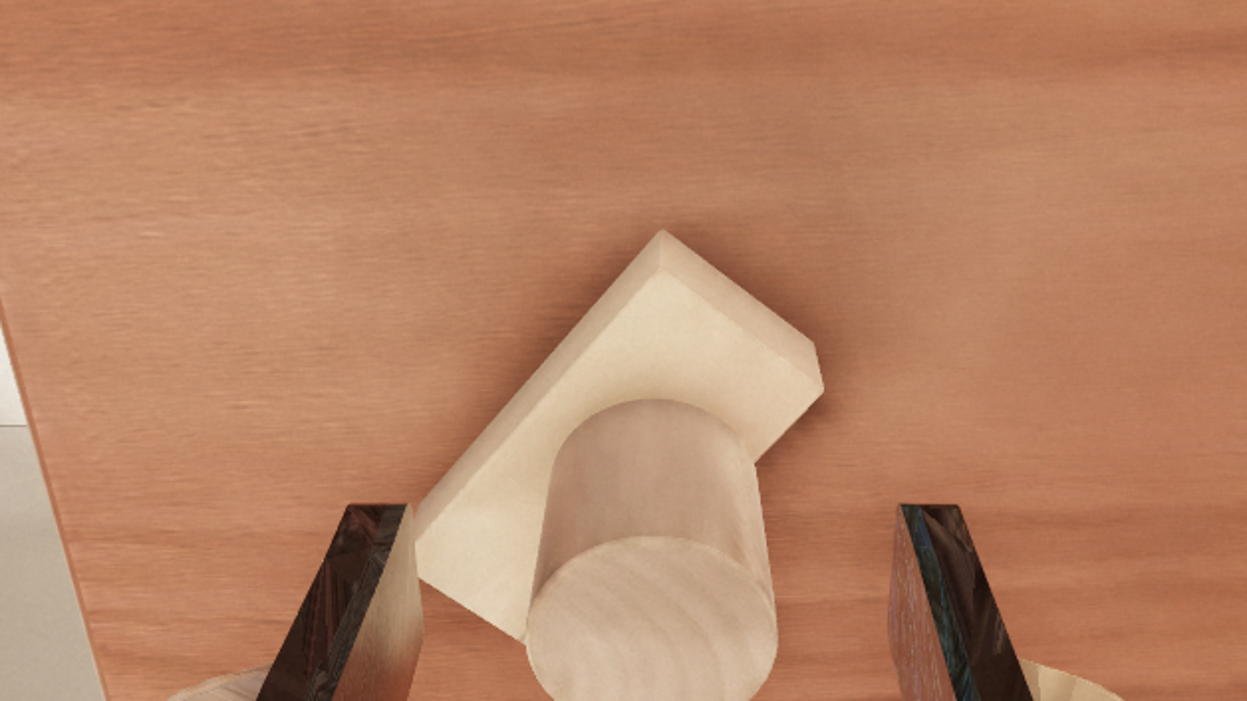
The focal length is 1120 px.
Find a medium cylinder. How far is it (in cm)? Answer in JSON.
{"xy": [680, 606], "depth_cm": 12.5}
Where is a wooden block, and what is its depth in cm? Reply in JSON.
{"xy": [682, 316], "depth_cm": 14.6}
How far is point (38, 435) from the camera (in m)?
0.17
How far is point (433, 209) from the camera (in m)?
0.16
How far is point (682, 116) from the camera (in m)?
0.15
